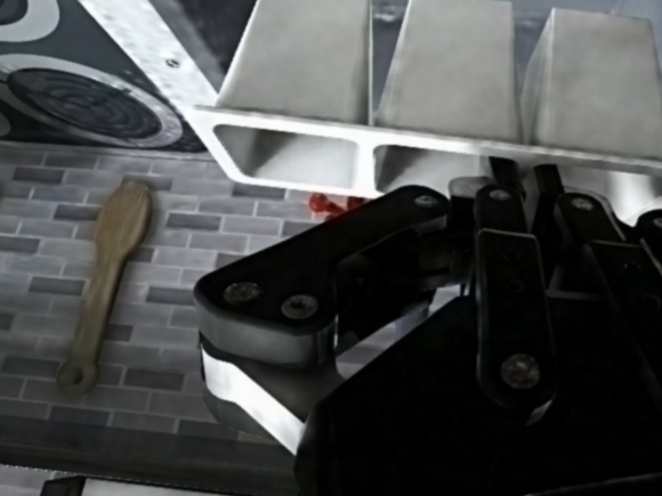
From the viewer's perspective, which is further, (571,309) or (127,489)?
(127,489)

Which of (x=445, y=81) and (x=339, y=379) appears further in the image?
(x=445, y=81)

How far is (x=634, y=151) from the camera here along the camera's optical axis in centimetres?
13.2

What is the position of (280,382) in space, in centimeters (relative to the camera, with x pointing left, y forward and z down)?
(0.7, 8.7, 2.0)

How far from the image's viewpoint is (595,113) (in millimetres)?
136

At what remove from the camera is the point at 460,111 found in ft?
0.458

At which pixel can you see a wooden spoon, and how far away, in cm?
(123, 226), 43.5 cm

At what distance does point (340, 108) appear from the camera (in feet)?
0.466

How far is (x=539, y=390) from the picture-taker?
0.069 metres

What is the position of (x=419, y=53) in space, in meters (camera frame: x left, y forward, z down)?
(-0.025, 0.147, -0.055)

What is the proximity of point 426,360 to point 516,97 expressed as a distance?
9.1cm

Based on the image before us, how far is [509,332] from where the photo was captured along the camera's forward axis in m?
0.078

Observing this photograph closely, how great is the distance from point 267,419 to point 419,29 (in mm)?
113

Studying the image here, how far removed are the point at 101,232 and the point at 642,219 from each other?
40.1 cm

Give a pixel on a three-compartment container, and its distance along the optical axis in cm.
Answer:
[587, 78], 14.1 cm

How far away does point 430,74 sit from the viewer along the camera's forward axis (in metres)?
0.144

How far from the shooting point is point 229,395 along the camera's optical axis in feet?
0.311

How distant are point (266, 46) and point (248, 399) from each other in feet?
0.326

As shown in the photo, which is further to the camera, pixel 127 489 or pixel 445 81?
pixel 127 489
